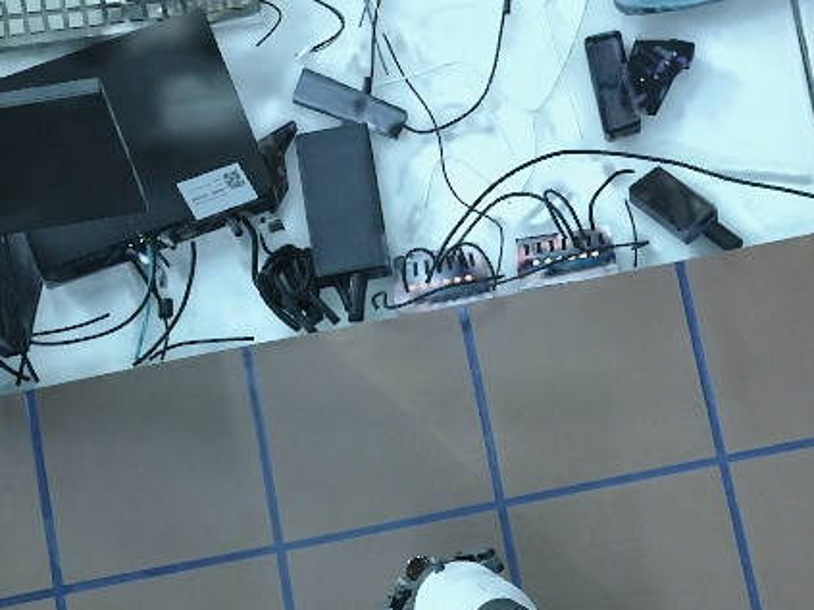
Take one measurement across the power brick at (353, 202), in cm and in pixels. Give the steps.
True size ≈ 8.5 cm
Edges: (306, 211), (380, 198)
Apparent size = √((380 − 306)² + (211 − 198)²) = 75 px
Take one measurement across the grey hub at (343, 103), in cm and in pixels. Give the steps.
True size ≈ 13.7 cm
Edges: (296, 84), (403, 127)
Apparent size = √((403 − 296)² + (127 − 84)²) = 115 px
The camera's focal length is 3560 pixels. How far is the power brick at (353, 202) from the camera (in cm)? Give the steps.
Depth = focal length × true size / apparent size = 3560 × 8.5 / 75 = 403.5 cm
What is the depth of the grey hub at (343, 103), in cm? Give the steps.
Depth = focal length × true size / apparent size = 3560 × 13.7 / 115 = 424.1 cm
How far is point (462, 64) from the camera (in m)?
4.10
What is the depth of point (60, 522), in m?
3.82
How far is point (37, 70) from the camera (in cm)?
405.8
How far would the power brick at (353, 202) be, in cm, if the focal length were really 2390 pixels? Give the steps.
Depth = focal length × true size / apparent size = 2390 × 8.5 / 75 = 270.9 cm
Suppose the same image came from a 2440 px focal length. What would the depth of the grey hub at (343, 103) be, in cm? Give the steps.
Depth = focal length × true size / apparent size = 2440 × 13.7 / 115 = 290.7 cm
